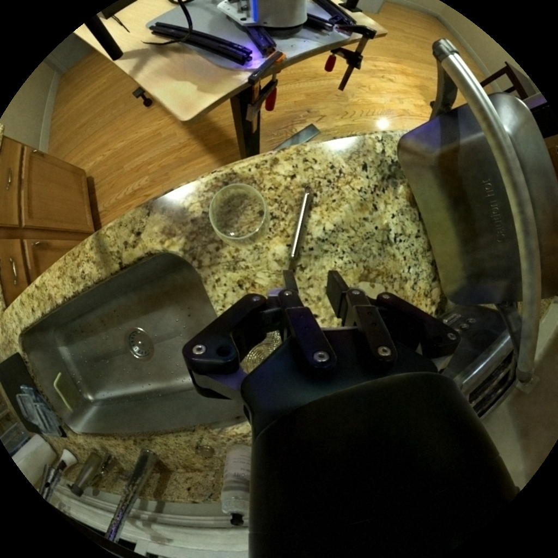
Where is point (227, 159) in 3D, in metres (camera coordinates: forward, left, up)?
(1.179, 0.310, 0.717)

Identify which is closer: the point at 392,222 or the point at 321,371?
the point at 321,371

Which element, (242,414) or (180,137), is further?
(180,137)

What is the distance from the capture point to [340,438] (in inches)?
1.33

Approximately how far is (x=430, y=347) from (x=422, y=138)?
281mm

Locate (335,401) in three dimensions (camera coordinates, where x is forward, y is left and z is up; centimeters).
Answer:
(4.2, -1.2, -2.6)

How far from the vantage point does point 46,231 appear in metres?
0.638

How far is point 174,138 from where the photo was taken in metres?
1.130

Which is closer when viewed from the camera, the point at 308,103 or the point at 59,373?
the point at 59,373

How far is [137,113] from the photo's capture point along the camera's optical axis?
3.504 feet

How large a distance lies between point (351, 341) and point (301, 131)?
4.066 ft

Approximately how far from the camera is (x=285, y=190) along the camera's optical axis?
0.353 meters

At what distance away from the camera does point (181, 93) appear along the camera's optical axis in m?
0.293

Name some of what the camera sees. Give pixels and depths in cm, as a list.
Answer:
- wooden cabinet door [52,201]: 68.2 cm
- metal wire skimmer spoon [302,213]: 34.4 cm
- clear drinking glass [247,217]: 34.8 cm
- sink faucet [145,458]: 36.1 cm

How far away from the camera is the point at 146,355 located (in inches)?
22.75

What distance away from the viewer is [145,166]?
1135mm

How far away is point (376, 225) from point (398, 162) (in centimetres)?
15.3

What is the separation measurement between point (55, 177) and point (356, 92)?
81.71 inches
